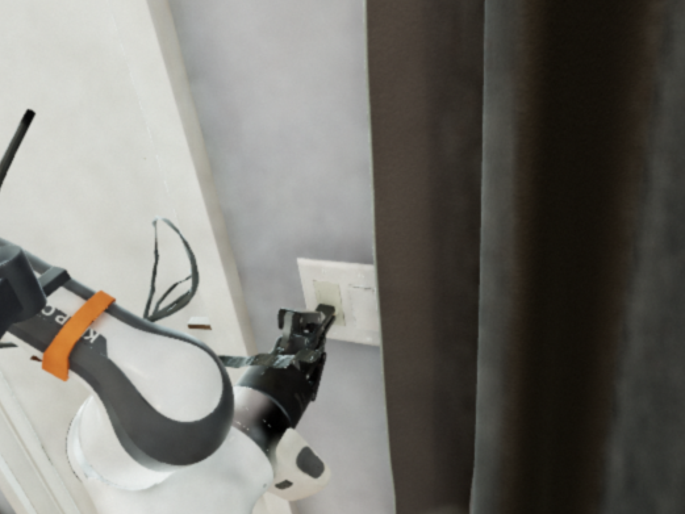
Need the closer of the point at (417, 468) and the light switch near (364, 297) to the camera. Use a full sentence.
=> Out of the point at (417, 468) and the light switch near (364, 297), closest to the camera is the light switch near (364, 297).
Does the camera see the point at (435, 317) at a greater distance than the point at (192, 338)?
=> Yes.
Could you work out the distance between the point at (232, 29) and the light switch near (364, 297)? Round it. Use a full sentence.
=> distance from the point at (232, 29) to the light switch near (364, 297) is roughly 34 centimetres
For the point at (639, 128) and the point at (232, 29), whose distance to the camera is larger? Use a full sentence.
=> Comparing the point at (639, 128) with the point at (232, 29), the object at greater depth is the point at (232, 29).
Let me know the depth of the point at (488, 293). Round it. Use a full sentence.
=> The point at (488, 293) has a depth from the camera of 46 centimetres.
How far do you reckon the point at (417, 468) is from the point at (343, 167)? Round it. Use a full sentence.
=> The actual distance between the point at (417, 468) and the point at (343, 167) is close to 43 centimetres.
